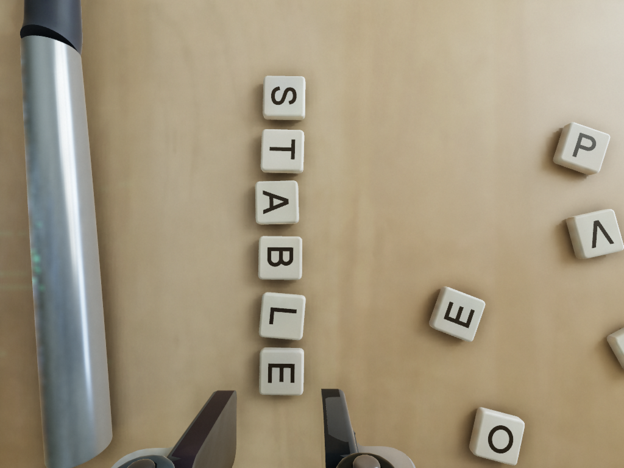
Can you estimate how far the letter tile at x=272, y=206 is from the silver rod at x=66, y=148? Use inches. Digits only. 3.1
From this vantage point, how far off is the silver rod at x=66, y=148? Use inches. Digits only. 4.7
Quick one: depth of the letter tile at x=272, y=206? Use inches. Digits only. 5.4
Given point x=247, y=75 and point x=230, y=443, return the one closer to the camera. point x=230, y=443
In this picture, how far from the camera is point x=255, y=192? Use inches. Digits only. 5.5
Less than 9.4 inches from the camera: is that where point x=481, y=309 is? yes
